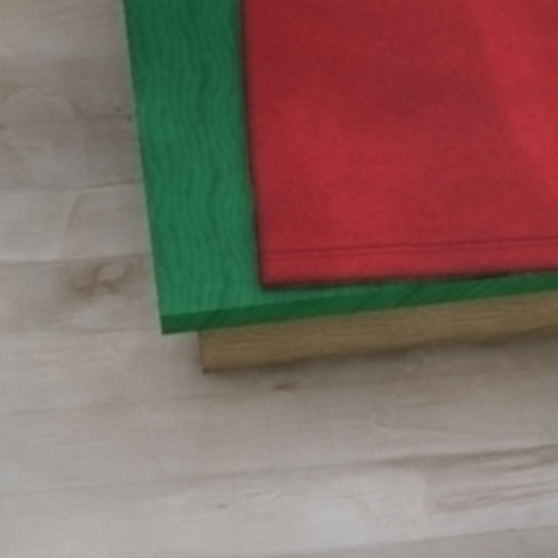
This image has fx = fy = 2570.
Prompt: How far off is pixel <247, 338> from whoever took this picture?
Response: Somewhere near 1.36 m.

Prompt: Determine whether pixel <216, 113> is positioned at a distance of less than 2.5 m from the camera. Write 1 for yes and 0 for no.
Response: 1

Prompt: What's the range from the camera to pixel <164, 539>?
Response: 1.34 m or so.

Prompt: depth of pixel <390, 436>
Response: Roughly 1.37 m.

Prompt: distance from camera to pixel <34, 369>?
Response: Around 1.39 m.

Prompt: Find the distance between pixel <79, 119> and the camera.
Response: The camera is 1.47 m from pixel <79, 119>.

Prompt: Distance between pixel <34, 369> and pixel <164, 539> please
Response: 0.12 m

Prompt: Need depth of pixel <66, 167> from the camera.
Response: Pixel <66, 167> sits about 1.46 m away.

